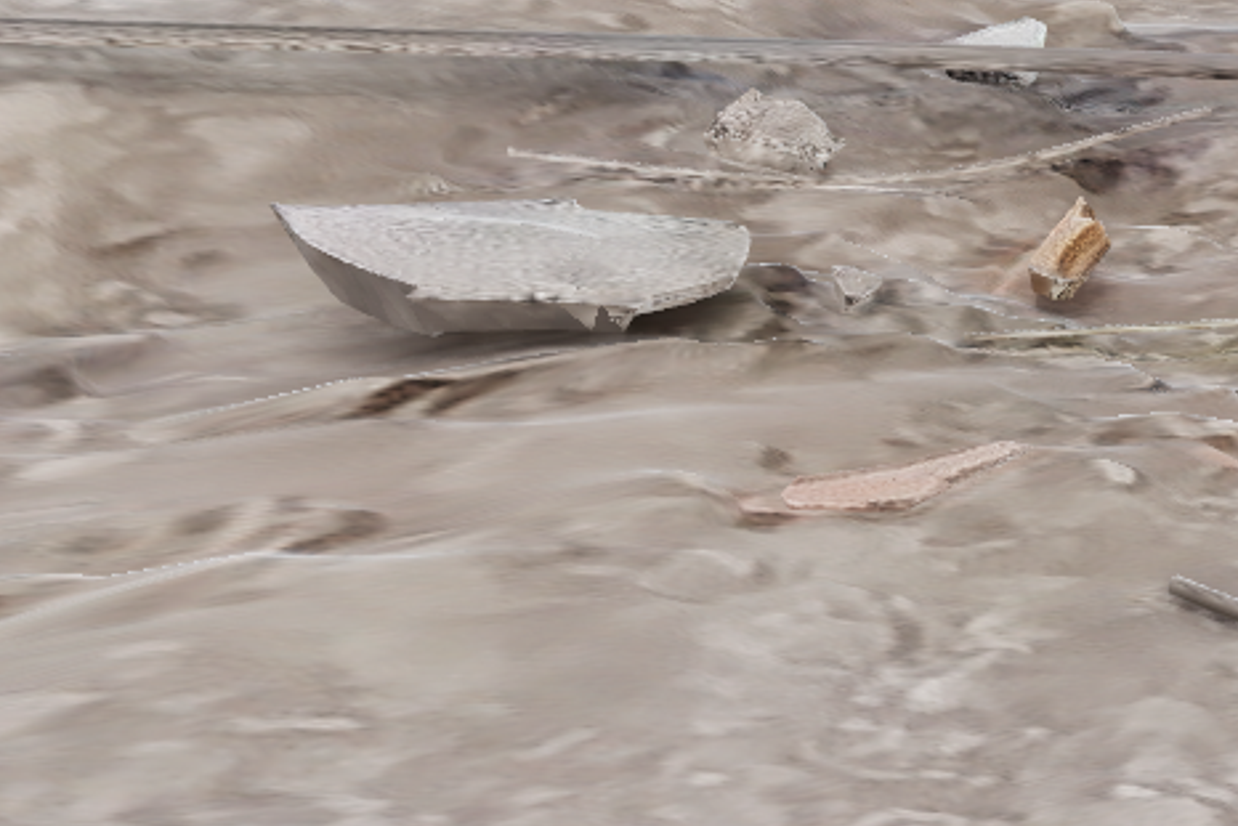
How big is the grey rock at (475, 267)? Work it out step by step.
Actual size ≈ 17.6 cm
Edge pixels: (313, 271), (743, 262)
Size in pixels = √((743 − 313)² + (271 − 262)²) = 430 px
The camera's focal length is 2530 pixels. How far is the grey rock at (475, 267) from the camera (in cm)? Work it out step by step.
Distance = focal length × actual size / size in pixels = 2530 × 17.6 / 430 = 103.6 cm
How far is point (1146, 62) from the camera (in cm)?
117.1
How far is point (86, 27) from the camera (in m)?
1.154
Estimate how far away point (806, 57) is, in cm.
116.7
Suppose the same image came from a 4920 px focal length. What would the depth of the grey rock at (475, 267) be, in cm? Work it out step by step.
Distance = focal length × actual size / size in pixels = 4920 × 17.6 / 430 = 201.4 cm
